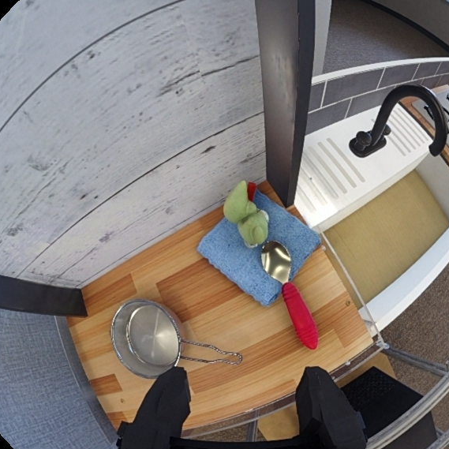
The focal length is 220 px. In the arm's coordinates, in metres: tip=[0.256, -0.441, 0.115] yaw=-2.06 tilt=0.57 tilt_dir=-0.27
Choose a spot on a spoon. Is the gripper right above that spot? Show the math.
Spoon: pixel (281, 256)
Where the gripper would land: (257, 331)
Gap right in the image ≈ 0.028 m
Gap up in the image ≈ 0.084 m
Image right, in the arm's axes = (cos(yaw), sin(yaw)) = (cos(-2.06), sin(-2.06)) = (-0.470, -0.883)
Image up, in the arm's axes = (-sin(yaw), cos(yaw)) = (0.883, -0.470)
Move = gap right · image right + gap up · image up = 0.028 · (-0.470, -0.883) + 0.084 · (0.883, -0.470) = (0.061, -0.064) m
New position = tip + move = (0.256, -0.441) + (0.061, -0.064) = (0.317, -0.505) m
Distance to move = √(0.061² + (-0.064)²) = 0.088 m
Lined up (within 0.02 m)? 0.088 ≥ 0.02, so no
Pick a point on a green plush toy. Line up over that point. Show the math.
Green plush toy: pixel (237, 207)
Where the gripper would land: (257, 331)
Gap right in the image ≈ -0.014 m
Gap up in the image ≈ 0.125 m
Image right, in the arm's axes = (cos(yaw), sin(yaw)) = (cos(-2.06), sin(-2.06)) = (-0.470, -0.883)
Image up, in the arm's axes = (-sin(yaw), cos(yaw)) = (0.883, -0.470)
Move = gap right · image right + gap up · image up = -0.014 · (-0.470, -0.883) + 0.125 · (0.883, -0.470) = (0.117, -0.046) m
New position = tip + move = (0.256, -0.441) + (0.117, -0.046) = (0.373, -0.487) m
Distance to move = √(0.117² + (-0.046)²) = 0.126 m
Lined up already (within 0.02 m)? 0.126 ≥ 0.02, so no
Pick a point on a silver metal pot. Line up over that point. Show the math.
Silver metal pot: pixel (141, 347)
Where the gripper would land: (257, 331)
Gap right in the image ≈ -0.146 m
Gap up in the image ≈ -0.035 m
Image right, in the arm's axes = (cos(yaw), sin(yaw)) = (cos(-2.06), sin(-2.06)) = (-0.470, -0.883)
Image up, in the arm's axes = (-sin(yaw), cos(yaw)) = (0.883, -0.470)
Move = gap right · image right + gap up · image up = -0.146 · (-0.470, -0.883) + (-0.035) · (0.883, -0.470) = (0.038, 0.145) m
New position = tip + move = (0.256, -0.441) + (0.038, 0.145) = (0.294, -0.296) m
Distance to move = √(0.038² + 0.145²) = 0.150 m
Lined up already (within 0.02 m)? 0.150 ≥ 0.02, so no
